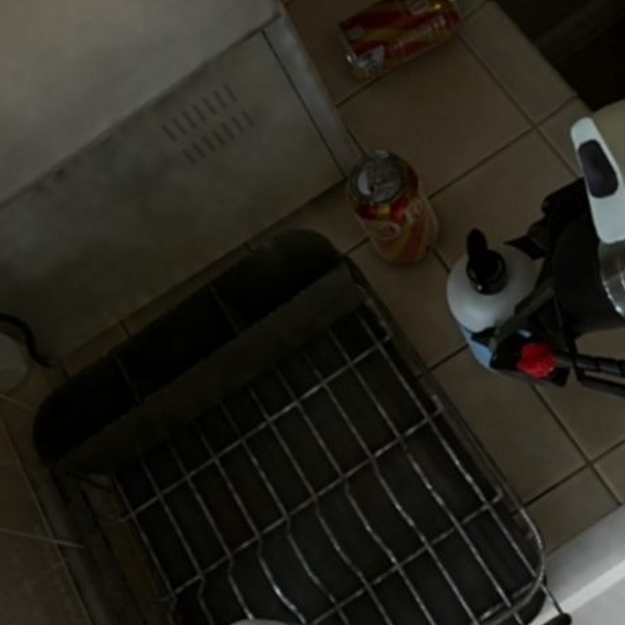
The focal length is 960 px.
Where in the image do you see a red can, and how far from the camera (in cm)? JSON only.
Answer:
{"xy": [382, 201], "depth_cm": 83.7}

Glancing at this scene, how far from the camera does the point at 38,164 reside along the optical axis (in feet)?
2.069

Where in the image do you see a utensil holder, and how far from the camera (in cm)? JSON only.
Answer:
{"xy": [108, 401], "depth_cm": 87.0}

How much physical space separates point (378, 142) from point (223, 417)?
12.85 inches

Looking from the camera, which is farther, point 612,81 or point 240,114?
point 612,81

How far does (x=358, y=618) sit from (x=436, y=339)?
0.266 metres

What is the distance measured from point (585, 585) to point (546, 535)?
0.171ft

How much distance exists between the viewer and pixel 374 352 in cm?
88.9

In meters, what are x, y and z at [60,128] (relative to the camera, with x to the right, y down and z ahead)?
(-0.158, -0.115, 0.616)

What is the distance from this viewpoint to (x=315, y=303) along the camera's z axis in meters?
0.817

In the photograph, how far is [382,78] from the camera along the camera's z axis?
1022 millimetres

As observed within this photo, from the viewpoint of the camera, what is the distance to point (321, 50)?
105.9cm

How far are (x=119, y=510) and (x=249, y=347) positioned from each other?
0.241 m

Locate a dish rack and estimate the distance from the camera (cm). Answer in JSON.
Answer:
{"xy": [231, 540], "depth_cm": 86.8}

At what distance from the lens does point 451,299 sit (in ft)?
2.200

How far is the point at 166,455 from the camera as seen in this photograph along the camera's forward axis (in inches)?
36.05

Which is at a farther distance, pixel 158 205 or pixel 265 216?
pixel 265 216

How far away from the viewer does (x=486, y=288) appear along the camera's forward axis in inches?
23.46

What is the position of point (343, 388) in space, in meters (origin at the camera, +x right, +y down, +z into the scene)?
(0.029, 0.070, 0.886)
